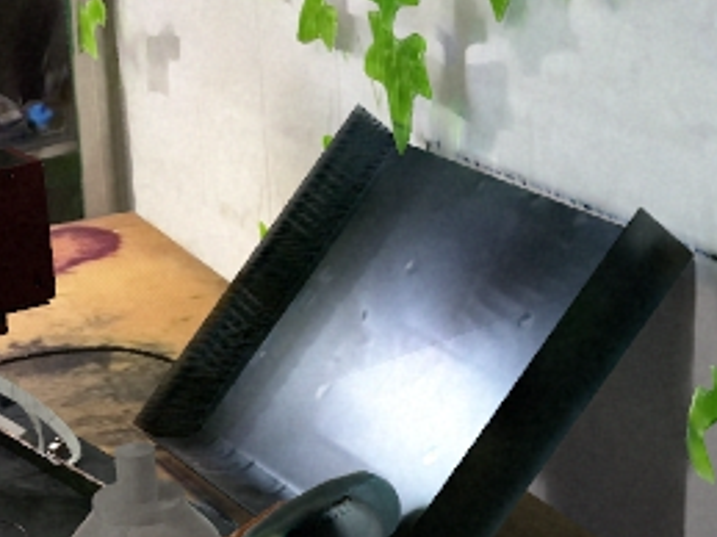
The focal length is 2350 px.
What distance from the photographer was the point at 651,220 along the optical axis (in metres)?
1.051

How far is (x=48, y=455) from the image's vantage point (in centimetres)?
122.4

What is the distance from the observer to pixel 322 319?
1.245 m

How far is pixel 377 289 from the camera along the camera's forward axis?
122.5cm

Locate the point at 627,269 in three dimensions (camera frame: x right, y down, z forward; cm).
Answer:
(11.8, 0.1, 105.1)

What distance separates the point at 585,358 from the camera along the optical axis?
41.46 inches

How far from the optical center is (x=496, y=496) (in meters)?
1.050

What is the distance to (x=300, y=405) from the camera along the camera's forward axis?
1.215m

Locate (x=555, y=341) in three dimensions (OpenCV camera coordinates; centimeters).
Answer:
(8.6, 3.2, 104.3)

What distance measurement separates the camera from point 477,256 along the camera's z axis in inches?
46.44

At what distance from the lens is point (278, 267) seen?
1266mm

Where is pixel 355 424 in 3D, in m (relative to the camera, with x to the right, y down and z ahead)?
(-0.001, 0.078, 1.172)
